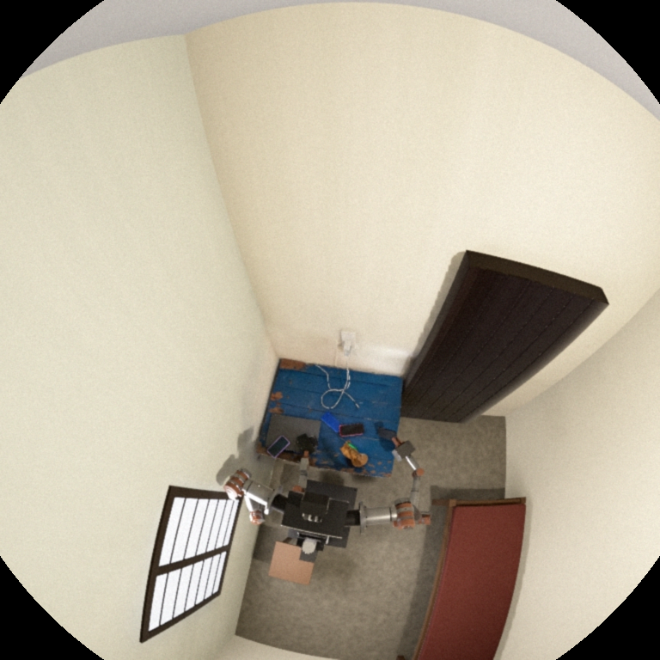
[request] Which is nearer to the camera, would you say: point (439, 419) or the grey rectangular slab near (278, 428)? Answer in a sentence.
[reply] Of point (439, 419) and the grey rectangular slab near (278, 428), the shallower in depth is the grey rectangular slab near (278, 428).
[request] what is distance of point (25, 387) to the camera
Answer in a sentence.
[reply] In this image, the depth of point (25, 387) is roughly 0.31 m.
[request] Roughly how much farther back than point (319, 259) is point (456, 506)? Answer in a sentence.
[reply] The additional distance from the camera to point (456, 506), beyond point (319, 259), is 0.43 m.
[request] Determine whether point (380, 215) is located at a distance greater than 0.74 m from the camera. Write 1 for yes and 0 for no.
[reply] 1
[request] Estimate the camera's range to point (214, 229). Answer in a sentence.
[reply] From the viewpoint of this photo, point (214, 229) is 1.03 m away.
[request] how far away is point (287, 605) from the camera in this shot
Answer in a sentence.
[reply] Relative to the camera, point (287, 605) sits at a depth of 1.59 m.
